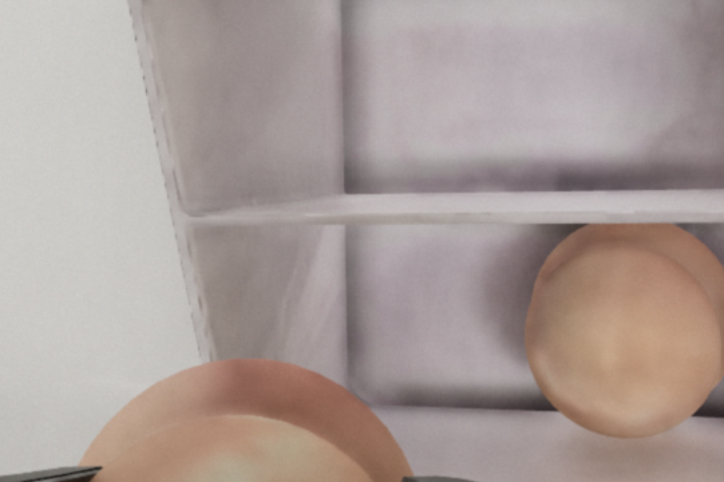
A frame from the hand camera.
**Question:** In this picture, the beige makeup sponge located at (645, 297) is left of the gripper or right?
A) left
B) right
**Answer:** B)

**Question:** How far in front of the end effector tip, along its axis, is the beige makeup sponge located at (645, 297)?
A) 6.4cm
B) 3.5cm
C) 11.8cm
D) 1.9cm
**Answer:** A)

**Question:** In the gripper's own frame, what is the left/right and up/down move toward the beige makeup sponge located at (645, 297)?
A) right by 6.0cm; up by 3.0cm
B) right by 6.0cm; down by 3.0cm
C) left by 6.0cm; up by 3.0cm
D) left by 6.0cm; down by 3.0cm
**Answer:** B)

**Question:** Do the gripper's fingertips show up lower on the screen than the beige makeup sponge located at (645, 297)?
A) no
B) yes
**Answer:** B)

